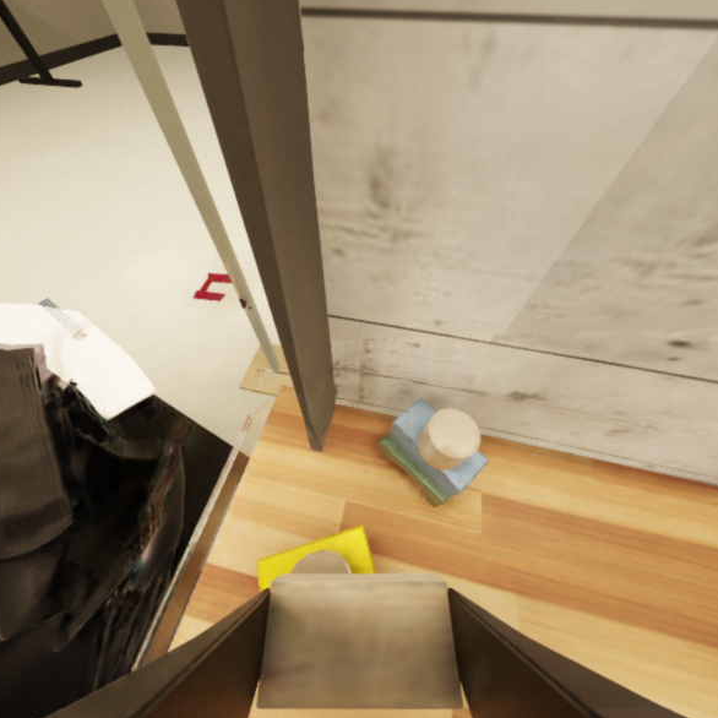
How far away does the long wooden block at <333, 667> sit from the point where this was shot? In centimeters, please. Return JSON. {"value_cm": 7.8}
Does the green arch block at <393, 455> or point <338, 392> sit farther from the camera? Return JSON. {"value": "point <338, 392>"}
